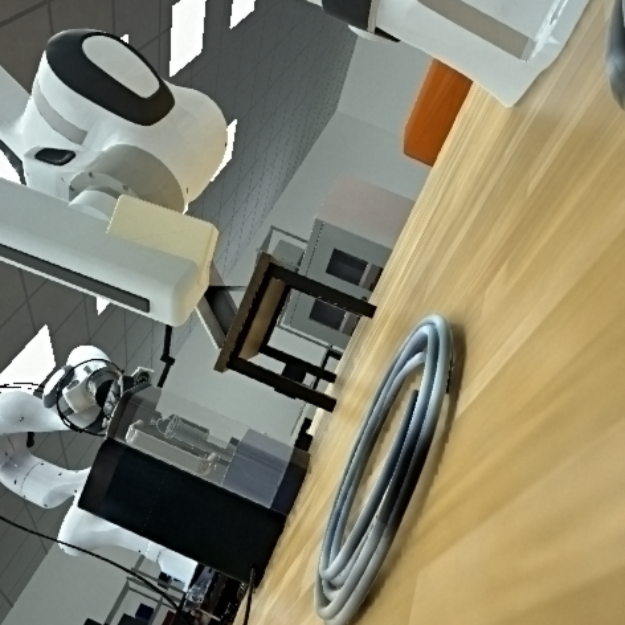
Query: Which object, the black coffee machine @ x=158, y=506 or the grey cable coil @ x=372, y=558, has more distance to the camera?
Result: The black coffee machine
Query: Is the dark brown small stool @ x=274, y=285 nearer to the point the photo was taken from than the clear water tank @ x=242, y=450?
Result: No
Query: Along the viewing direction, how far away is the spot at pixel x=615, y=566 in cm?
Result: 8.6 cm
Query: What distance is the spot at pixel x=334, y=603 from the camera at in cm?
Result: 22.0 cm
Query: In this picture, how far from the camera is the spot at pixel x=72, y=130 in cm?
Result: 49.5 cm
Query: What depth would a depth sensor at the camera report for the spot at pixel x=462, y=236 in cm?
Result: 35.4 cm
